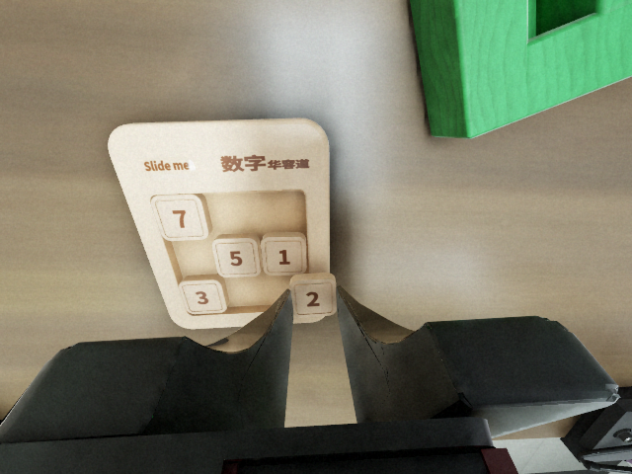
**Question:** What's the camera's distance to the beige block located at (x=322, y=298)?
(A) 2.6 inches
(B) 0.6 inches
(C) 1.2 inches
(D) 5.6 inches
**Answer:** D

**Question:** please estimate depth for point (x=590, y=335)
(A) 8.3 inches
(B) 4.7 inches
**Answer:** A

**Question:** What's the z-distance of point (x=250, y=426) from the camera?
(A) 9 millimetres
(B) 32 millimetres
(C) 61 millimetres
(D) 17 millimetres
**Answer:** C

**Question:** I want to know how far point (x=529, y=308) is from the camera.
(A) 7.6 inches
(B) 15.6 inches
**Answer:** A

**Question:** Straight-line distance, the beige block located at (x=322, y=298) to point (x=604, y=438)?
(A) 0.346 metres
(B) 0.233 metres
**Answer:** A

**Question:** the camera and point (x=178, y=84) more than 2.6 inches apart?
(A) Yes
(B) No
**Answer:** A

